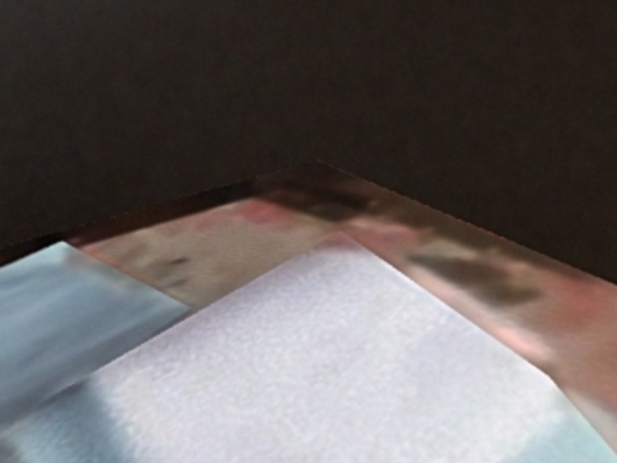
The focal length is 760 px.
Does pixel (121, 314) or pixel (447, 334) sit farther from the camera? Pixel (121, 314).
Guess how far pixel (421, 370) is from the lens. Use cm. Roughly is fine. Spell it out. Twenty-eight centimetres.
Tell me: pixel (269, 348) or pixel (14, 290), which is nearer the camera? Pixel (269, 348).
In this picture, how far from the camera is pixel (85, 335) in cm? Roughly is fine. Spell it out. Thirty-five centimetres.
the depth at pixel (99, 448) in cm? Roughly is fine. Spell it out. Twenty-four centimetres.
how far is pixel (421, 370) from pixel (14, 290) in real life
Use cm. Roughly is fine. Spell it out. Twenty-four centimetres.
